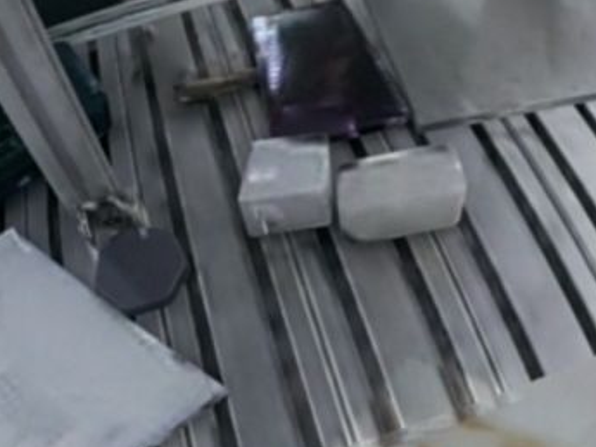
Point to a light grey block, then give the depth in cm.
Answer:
(282, 166), 34.2 cm

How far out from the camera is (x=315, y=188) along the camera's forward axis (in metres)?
0.332

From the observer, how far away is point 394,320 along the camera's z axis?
32.7 centimetres

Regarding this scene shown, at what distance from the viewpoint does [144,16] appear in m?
0.492

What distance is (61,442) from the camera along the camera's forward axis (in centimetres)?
29.7

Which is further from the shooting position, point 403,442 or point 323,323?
point 323,323

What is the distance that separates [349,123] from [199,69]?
0.458 feet

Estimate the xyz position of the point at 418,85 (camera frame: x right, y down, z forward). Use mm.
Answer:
(81, -92, 407)

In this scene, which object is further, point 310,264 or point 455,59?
point 455,59

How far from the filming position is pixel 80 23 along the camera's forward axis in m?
0.499

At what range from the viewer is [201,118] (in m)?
0.420

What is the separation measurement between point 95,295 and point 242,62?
20.2 cm

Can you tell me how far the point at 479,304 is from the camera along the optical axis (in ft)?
1.074

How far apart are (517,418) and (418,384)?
0.176ft

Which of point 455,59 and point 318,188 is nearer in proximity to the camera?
point 318,188

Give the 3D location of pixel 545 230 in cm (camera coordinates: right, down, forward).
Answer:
(14.5, 0.3, 35.0)

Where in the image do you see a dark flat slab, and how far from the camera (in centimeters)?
(304,52), 43.3 centimeters

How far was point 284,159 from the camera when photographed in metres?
0.345

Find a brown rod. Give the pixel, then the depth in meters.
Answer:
(251, 78), 0.423 meters

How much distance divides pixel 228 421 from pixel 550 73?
31.0 cm
